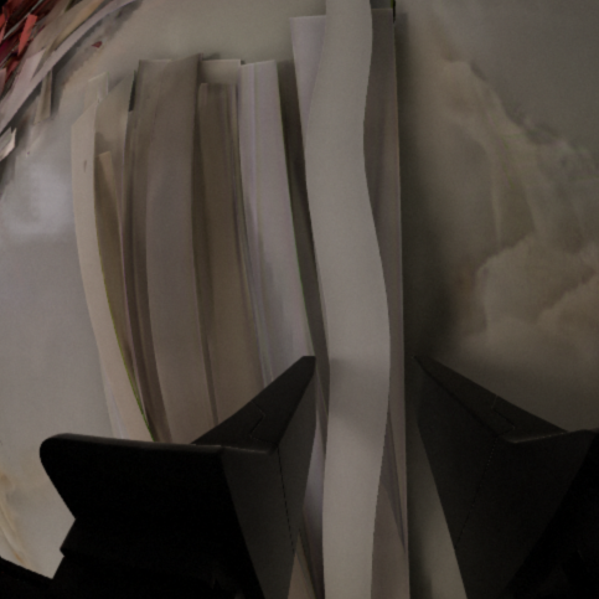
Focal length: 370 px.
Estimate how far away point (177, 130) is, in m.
0.117
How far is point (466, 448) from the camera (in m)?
0.071
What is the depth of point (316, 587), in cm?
12.4
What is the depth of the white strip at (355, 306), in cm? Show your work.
True span: about 1.8 cm
Edges: (326, 307), (387, 305)
Span in the image = sqrt((387 - 326)^2 + (307 - 305)^2) = 61 px
Depth = focal length * true span / span in the image = 370 * 1.8 / 61 = 10.9 cm
